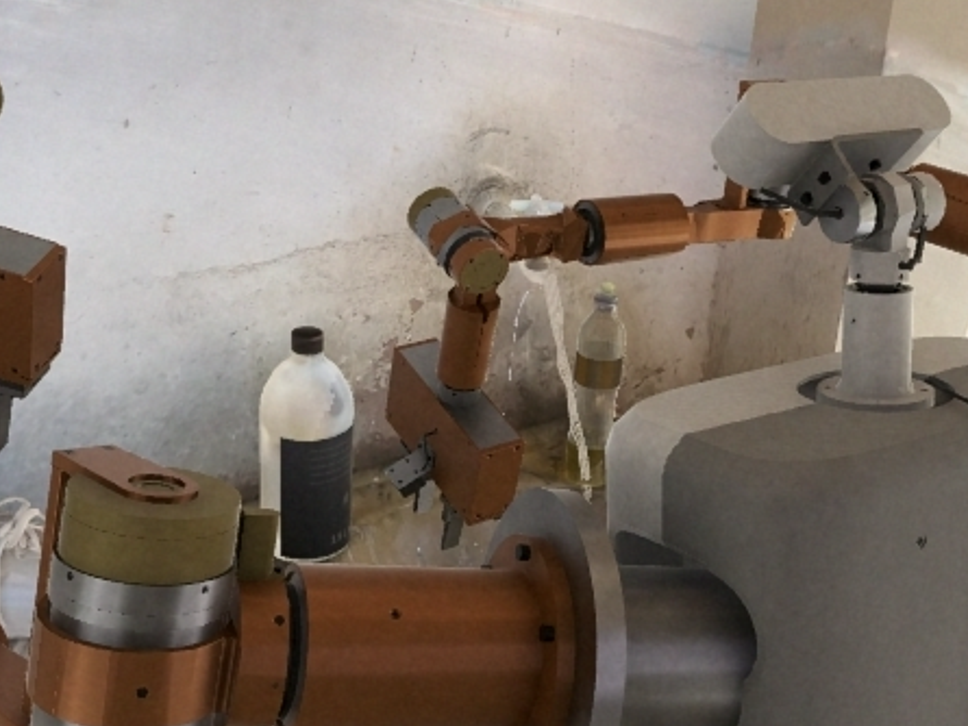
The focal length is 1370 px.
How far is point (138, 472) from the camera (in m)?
0.612
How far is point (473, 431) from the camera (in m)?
1.143
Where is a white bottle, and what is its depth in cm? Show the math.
Location: (305, 401)
Edge pixels: (261, 455), (352, 455)
Apparent size = 352 - 261 = 91 px
Actual size ~ 9.0 cm
Distance = focal length * actual size / apparent size = 1370 * 9.0 / 91 = 135.5 cm
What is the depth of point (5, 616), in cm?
120.1
